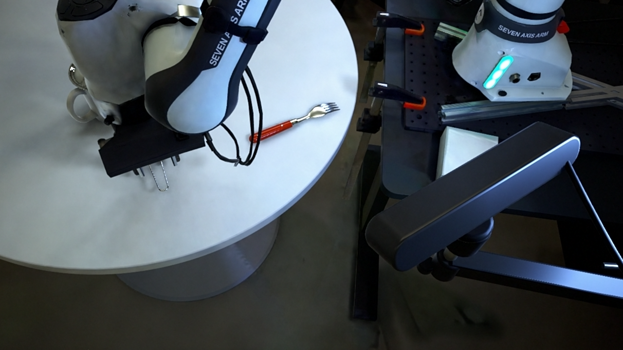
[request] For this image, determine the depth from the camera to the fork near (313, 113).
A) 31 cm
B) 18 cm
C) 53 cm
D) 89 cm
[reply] D)
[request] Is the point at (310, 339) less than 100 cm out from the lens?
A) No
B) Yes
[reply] A)
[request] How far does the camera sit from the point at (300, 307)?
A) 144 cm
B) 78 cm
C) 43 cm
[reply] A)
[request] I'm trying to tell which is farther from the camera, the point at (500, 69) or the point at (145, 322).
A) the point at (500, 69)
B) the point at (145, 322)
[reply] B)
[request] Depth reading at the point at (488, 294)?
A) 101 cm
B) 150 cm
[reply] B)
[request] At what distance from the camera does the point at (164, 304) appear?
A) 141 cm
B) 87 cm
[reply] A)
